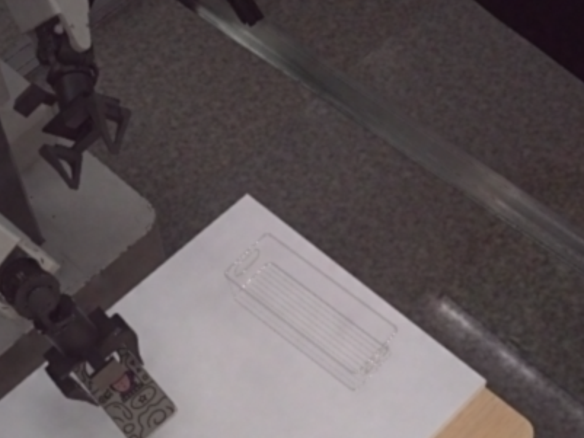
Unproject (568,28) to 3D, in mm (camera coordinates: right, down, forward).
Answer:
(591, -407, 2936)

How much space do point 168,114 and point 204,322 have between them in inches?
40.69

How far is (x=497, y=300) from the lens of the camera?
8.924ft

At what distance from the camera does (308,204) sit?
9.398ft

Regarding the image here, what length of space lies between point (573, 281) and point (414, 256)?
32.0cm

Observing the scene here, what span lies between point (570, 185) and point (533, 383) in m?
0.473

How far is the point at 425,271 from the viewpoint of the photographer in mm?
2764

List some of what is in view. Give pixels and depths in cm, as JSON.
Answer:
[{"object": "clear plastic bin", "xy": [277, 290], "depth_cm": 208.5}]

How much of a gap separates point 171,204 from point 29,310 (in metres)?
1.135

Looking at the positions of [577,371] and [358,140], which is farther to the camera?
[358,140]

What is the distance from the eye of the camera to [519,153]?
291.5 centimetres

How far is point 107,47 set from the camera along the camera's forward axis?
10.244ft

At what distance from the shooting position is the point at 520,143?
292.9 centimetres

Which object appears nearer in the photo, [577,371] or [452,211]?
[577,371]

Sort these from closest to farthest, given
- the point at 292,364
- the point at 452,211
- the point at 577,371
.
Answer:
the point at 292,364 < the point at 577,371 < the point at 452,211

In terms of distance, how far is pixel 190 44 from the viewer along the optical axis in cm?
311.7

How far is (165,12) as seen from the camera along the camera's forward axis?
317.3cm

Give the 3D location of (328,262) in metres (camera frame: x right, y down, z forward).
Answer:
(0.056, 0.067, 2.110)
